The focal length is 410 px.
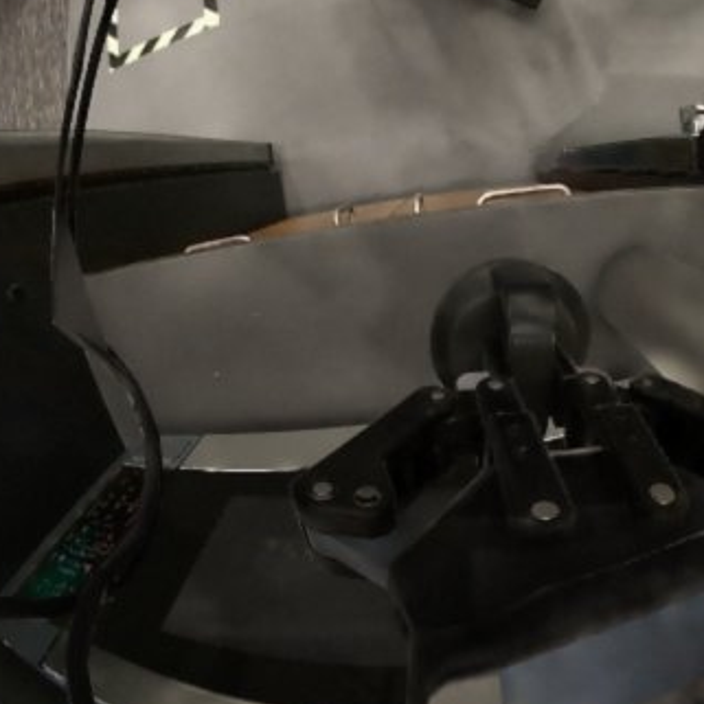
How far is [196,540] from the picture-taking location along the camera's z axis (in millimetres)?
279

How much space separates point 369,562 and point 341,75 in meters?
1.209

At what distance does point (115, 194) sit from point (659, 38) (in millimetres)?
1428

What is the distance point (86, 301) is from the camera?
0.132 metres

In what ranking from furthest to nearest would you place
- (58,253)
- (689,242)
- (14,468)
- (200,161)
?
1. (200,161)
2. (14,468)
3. (689,242)
4. (58,253)

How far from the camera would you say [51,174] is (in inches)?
15.10

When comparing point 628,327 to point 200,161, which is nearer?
point 628,327

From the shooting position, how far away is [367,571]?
83 mm

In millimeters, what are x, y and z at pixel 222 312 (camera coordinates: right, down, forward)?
(-123, -34, 381)

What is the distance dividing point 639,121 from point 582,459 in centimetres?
126.8

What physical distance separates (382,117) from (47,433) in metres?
1.059

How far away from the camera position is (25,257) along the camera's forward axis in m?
0.360

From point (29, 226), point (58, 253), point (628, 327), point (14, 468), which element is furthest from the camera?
point (29, 226)

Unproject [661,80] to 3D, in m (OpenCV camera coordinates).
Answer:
(0.888, -0.773, 0.767)

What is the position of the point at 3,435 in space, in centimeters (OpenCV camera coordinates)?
(-36.6, 10.4, 32.6)

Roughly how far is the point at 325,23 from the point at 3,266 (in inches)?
42.00

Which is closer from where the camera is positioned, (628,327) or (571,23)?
(628,327)

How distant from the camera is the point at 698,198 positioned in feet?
0.813

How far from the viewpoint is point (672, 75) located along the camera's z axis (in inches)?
29.51

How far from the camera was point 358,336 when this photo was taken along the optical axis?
363mm

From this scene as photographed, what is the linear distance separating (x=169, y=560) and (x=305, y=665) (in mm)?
137

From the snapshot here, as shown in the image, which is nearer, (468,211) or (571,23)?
(468,211)

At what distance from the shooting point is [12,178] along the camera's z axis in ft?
1.073
